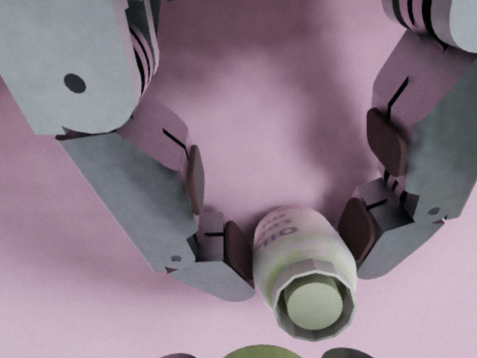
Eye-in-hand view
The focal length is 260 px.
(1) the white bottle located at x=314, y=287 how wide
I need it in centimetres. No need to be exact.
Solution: 5 cm
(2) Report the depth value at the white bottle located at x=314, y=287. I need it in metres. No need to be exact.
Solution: 0.11 m
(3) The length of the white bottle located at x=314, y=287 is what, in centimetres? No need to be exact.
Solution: 8 cm
